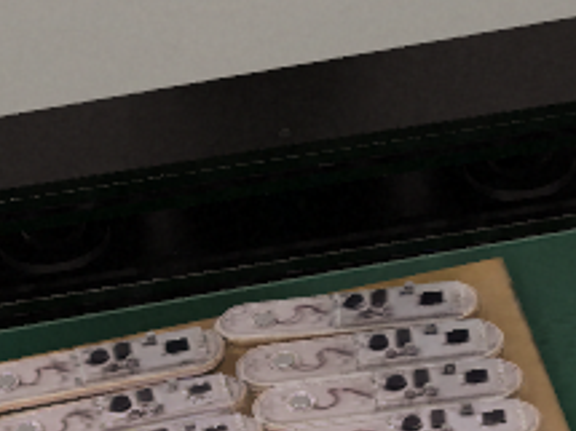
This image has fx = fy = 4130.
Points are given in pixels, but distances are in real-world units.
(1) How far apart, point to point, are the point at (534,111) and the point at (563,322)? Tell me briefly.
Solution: My estimate is 67 centimetres.
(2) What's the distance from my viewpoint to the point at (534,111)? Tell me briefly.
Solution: It's about 292 centimetres away.
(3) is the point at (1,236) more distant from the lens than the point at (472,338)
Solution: Yes
